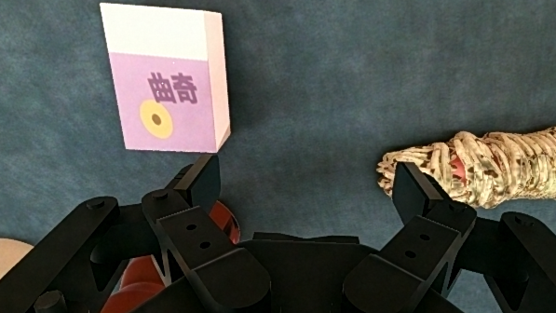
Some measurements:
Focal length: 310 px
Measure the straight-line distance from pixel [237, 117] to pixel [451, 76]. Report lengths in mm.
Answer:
156 millimeters
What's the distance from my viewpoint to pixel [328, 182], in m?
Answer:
0.247 meters
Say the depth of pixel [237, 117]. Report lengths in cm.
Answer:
23.4 centimeters
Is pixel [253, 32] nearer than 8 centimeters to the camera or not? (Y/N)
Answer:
N
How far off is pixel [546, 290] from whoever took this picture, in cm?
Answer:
7.2 centimeters
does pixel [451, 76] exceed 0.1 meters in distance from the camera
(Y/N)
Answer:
Y
